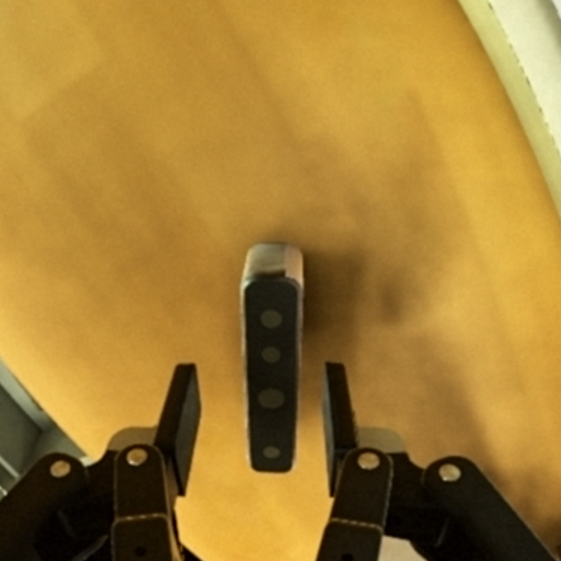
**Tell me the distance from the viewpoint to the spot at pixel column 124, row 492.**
102 mm

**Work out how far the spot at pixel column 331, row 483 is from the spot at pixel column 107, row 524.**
59 mm

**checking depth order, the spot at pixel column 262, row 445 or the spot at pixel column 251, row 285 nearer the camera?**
the spot at pixel column 251, row 285

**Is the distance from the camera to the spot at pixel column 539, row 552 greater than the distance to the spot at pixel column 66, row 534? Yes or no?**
no

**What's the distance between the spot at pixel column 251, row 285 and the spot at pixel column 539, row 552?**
99 mm

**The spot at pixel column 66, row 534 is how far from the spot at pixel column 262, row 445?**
75 mm

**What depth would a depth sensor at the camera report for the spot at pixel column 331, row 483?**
125 mm

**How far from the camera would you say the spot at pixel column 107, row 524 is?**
111 mm

